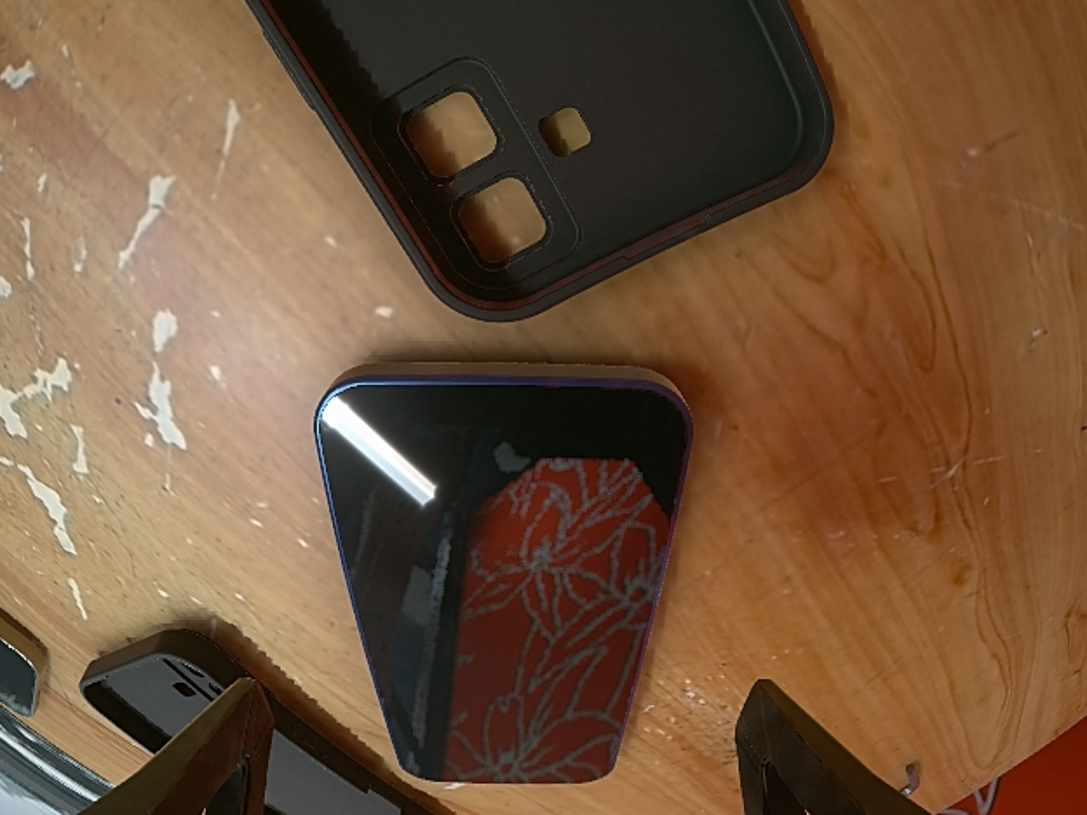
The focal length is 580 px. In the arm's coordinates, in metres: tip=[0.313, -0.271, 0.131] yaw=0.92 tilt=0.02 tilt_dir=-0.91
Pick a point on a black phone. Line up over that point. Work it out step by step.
Black phone: pixel (525, 518)
Going straight down, the gripper lands at: (503, 596)
Offset right in the picture: about 0.004 m
Offset up in the picture: about 0.022 m
Picture right, in the arm's axes = (cos(yaw), sin(yaw)) = (cos(0.92), sin(0.92)) = (0.606, 0.796)
Picture up, in the arm's axes = (-sin(yaw), cos(yaw)) = (-0.796, 0.606)
Move = offset right * picture right + offset up * picture up = 0.004 * (0.606, 0.796) + 0.022 * (-0.796, 0.606) = (-0.015, 0.017) m
New position = tip + move = (0.313, -0.271) + (-0.015, 0.017) = (0.298, -0.254) m
Length of the move = sqrt((-0.015)^2 + 0.017^2) = 0.023 m
Already lined up (within 0.02 m)? 0.023 >= 0.02, so no
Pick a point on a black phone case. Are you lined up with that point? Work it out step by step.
Black phone case: pixel (748, 84)
Going straight down, the gripper lands at: (503, 596)
Offset right in the picture: about 0.041 m
Offset up in the picture: about 0.107 m
Picture right, in the arm's axes = (cos(yaw), sin(yaw)) = (cos(0.92), sin(0.92)) = (0.606, 0.796)
Picture up, in the arm's axes = (-sin(yaw), cos(yaw)) = (-0.796, 0.606)
Move = offset right * picture right + offset up * picture up = 0.041 * (0.606, 0.796) + 0.107 * (-0.796, 0.606) = (-0.060, 0.097) m
New position = tip + move = (0.313, -0.271) + (-0.060, 0.097) = (0.253, -0.174) m
Length of the move = sqrt((-0.060)^2 + 0.097^2) = 0.114 m
Lined up (within 0.02 m)? 0.114 >= 0.02, so no
